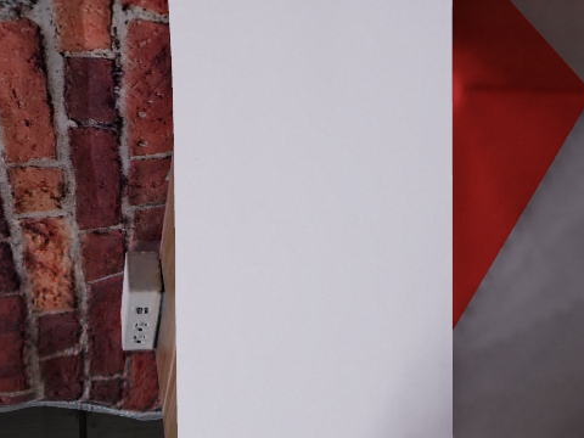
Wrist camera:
measured depth of the white box at x=141, y=276 ... 92.9 centimeters
point x=438, y=77 depth from viewpoint ... 8.7 centimeters
point x=512, y=363 depth estimate ... 14.3 centimeters
point x=493, y=419 range from camera ... 16.0 centimeters
deeper of point x=445, y=437 and point x=124, y=125 ... point x=124, y=125
point x=79, y=186 camera distance ... 88.9 centimeters
point-to-point distance point x=512, y=363–the white box at x=141, y=276 ... 82.4 centimeters
depth at point x=324, y=323 ... 12.6 centimeters
